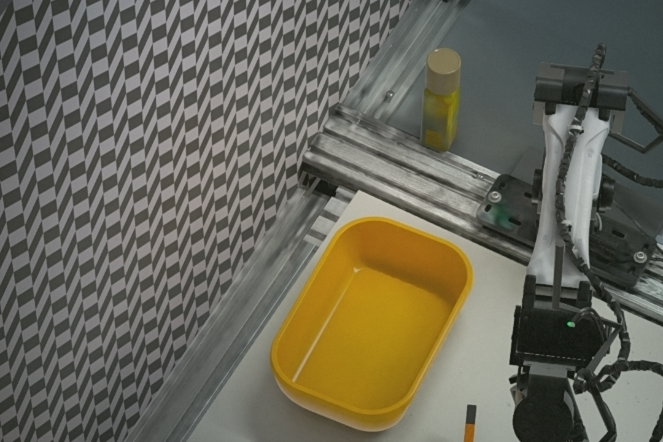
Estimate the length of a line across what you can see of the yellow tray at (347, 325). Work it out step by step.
True size ≈ 16.7 cm
Opposite edges: (304, 285), (435, 356)
Apparent size = √((435 - 304)² + (356 - 285)²) = 149 px
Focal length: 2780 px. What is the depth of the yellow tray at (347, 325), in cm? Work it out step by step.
Distance from the camera = focal length · true size / apparent size = 2780 · 16.7 / 149 = 311.6 cm
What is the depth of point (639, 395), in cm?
302.7
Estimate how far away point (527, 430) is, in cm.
259.2
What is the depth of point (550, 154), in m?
2.688
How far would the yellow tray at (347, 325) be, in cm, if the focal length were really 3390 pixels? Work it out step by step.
Distance from the camera = focal length · true size / apparent size = 3390 · 16.7 / 149 = 380.0 cm
